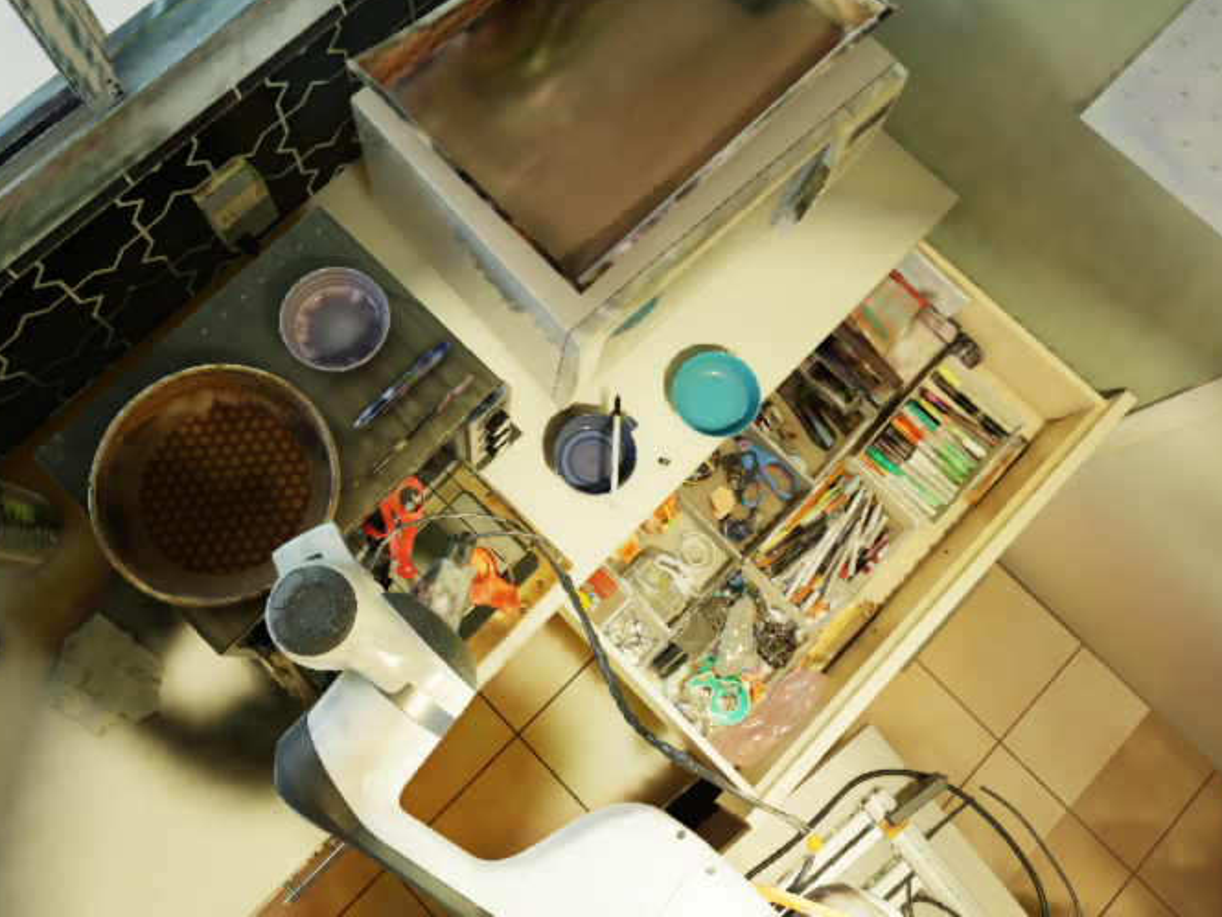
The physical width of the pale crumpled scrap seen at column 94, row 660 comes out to 0.14 m.
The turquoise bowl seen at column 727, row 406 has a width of 0.12 m.
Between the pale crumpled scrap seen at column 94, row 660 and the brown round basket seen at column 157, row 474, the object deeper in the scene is the pale crumpled scrap.
